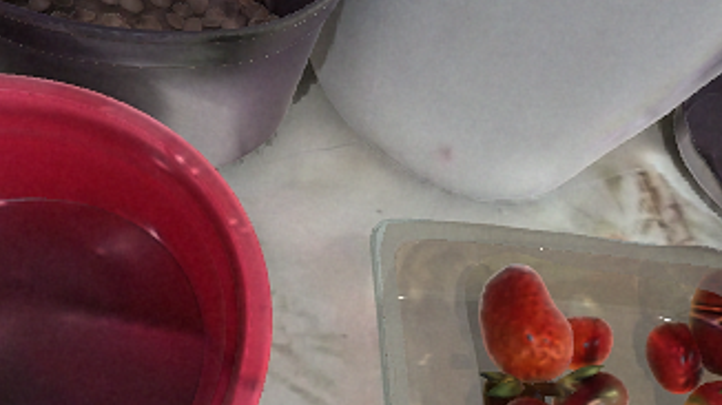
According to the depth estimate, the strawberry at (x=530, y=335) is 0.152 metres from the camera.
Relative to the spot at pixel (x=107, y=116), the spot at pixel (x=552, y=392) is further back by 0.056 metres.
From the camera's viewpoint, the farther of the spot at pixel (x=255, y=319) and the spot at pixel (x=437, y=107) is the spot at pixel (x=437, y=107).
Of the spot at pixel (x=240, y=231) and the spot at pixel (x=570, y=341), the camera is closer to the spot at pixel (x=240, y=231).
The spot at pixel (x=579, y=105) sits 0.177 metres from the camera.
